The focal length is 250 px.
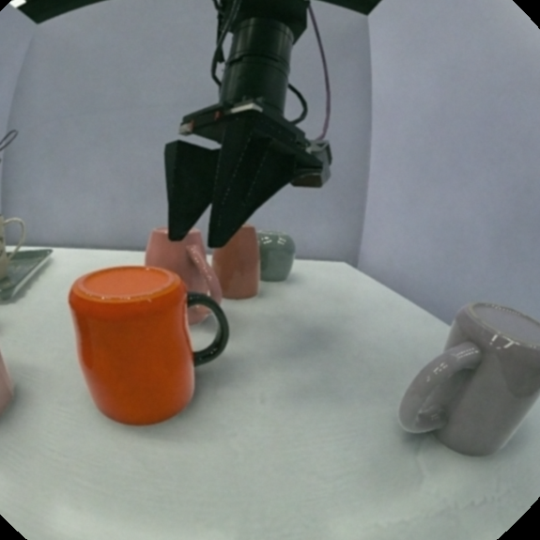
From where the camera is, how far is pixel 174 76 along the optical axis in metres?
0.50

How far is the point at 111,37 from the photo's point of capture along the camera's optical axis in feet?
1.34

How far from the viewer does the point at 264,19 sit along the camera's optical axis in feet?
0.45

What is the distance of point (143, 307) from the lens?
0.381ft

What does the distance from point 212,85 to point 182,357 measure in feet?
2.20

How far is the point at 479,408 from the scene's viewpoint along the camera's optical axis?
0.10m

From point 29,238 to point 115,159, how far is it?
419mm

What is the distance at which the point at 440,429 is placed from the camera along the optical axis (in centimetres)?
12.3

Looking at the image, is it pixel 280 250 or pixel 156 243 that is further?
pixel 280 250

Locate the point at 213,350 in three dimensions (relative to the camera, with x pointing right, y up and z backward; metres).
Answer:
(-0.045, -0.065, -0.192)

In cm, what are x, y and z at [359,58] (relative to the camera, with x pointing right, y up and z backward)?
(28.4, 64.9, -54.4)

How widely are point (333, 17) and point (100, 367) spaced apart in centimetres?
98.9

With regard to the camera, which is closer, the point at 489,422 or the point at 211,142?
the point at 489,422

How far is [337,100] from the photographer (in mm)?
581

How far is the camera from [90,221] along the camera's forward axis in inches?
22.57

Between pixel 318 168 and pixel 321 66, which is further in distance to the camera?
pixel 321 66

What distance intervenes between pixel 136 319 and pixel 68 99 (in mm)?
829
